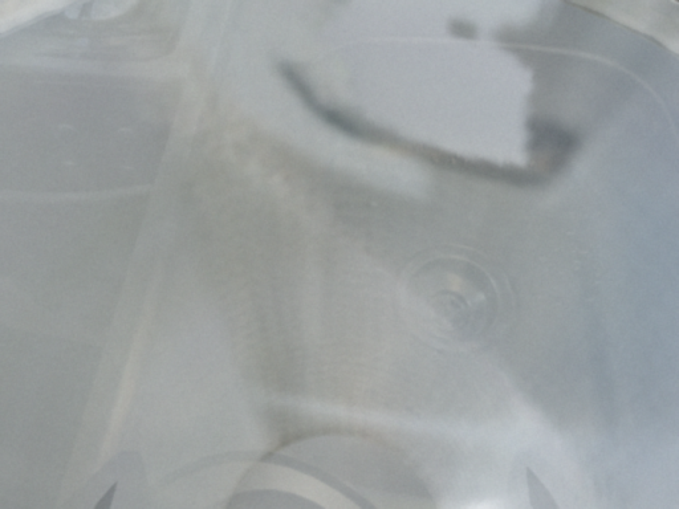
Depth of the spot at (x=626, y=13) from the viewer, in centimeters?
Somewhere near 5.1 cm.
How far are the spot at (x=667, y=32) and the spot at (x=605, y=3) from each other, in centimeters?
0.6 cm
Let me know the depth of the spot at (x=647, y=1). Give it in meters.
It's roughly 0.050 m from the lens.
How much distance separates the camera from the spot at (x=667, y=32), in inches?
1.9 in, roughly.
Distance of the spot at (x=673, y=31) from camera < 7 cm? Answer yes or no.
Yes
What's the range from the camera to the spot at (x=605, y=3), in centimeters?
Somewhere near 5.2 cm.
